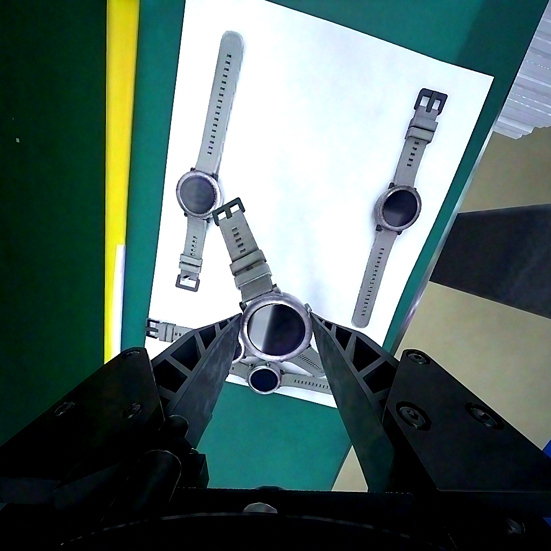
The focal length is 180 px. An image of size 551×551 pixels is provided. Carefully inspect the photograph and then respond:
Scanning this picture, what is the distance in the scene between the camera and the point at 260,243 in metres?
0.210

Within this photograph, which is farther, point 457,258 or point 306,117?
point 457,258

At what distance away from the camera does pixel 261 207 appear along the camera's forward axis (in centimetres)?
20.0

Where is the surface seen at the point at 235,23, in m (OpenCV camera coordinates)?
(-0.037, -0.233, 0.163)

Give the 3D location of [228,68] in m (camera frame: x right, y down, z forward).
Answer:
(-0.044, -0.197, 0.168)

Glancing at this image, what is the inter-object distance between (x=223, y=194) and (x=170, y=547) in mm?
221

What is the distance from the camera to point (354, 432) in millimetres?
56

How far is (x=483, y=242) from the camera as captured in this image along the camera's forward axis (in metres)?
0.241

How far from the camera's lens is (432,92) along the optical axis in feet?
0.564

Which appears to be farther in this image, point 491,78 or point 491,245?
point 491,245

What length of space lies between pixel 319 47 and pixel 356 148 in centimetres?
9.5

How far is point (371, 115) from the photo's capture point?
0.180 metres

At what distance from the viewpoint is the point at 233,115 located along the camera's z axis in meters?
0.180

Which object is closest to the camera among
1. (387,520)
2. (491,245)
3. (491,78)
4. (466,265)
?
(387,520)

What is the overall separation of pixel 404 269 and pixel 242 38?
29.0cm

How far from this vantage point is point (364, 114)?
0.589 feet

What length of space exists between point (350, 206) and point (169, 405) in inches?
8.69

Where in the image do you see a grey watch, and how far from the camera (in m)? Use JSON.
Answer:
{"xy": [284, 338], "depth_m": 0.112}
